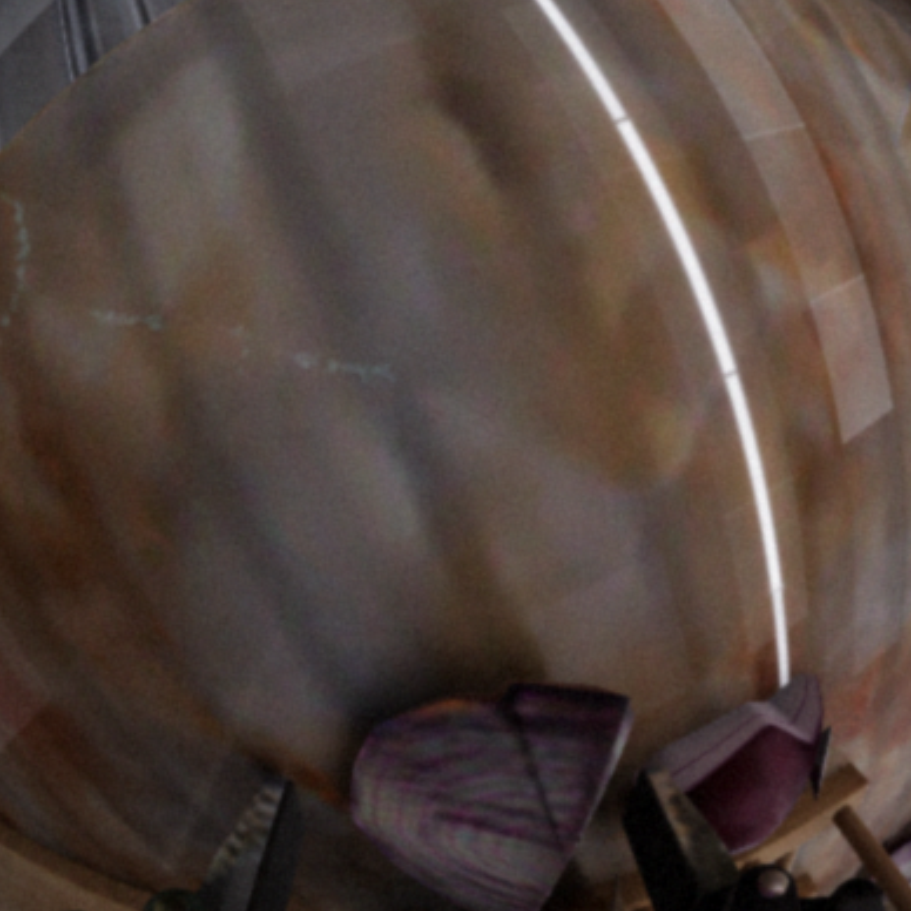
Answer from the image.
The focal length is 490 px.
(1) Gripper needs to face the surface at 252,595. What's the shift across and up/down, in centimetres? Tell me briefly.
Solution: 4.8 centimeters to the left and 4.5 centimeters up to line up with the surface at 252,595.
(2) Which horizontal and vertical shift centers the end effector on the surface at 813,247, in centimetres? Tell me briefly.
Solution: 8.4 centimeters to the right and 12.7 centimeters up to line up with the surface at 813,247.
(3) Per the end effector's camera, does it need to go up or down to point at the surface at 329,829? Tell me briefly.
Solution: Go down to aim at the surface at 329,829.
(4) Could you tell me how far to the left or right the surface at 329,829 is from the fingers, in centimetres? Tell me briefly.
Solution: Just about 3.9 centimeters to the left.
(5) In this picture, how far from the camera is the surface at 329,829, in centimetres? Tell me briefly.
Solution: The depth is 11.5 centimeters.
